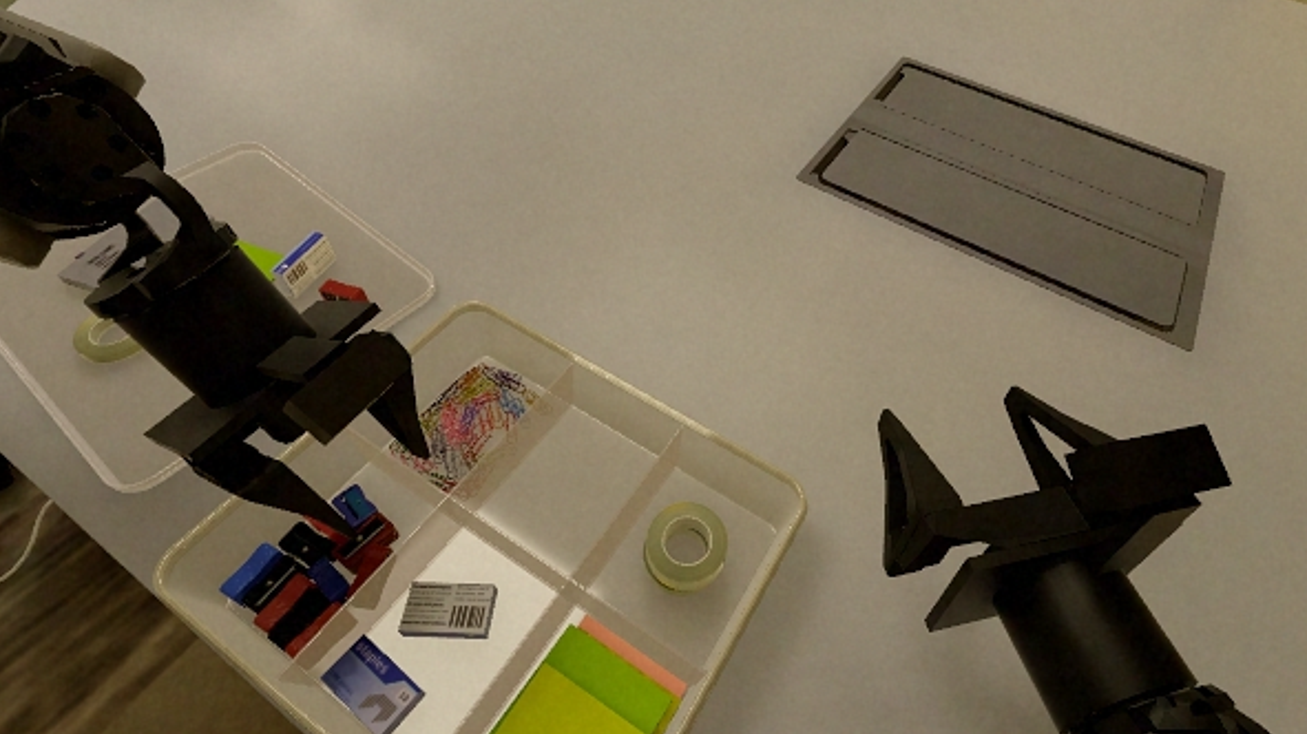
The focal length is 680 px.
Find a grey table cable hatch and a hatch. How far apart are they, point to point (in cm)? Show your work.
Grey table cable hatch: at (949, 144), depth ≈ 78.1 cm
Hatch: at (945, 195), depth ≈ 72.1 cm
Offset across the image ≈ 7.3 cm
Depth offset = 78.1 - 72.1 = 6.0 cm
Straight-line distance = √(offset across the image² + depth offset²) = √(7.3² + 6.0²) = 9.4 cm
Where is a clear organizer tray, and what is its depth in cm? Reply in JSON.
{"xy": [520, 509], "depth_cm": 46.7}
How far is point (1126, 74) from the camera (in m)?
0.92
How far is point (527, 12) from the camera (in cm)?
90.6
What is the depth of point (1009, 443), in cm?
53.3
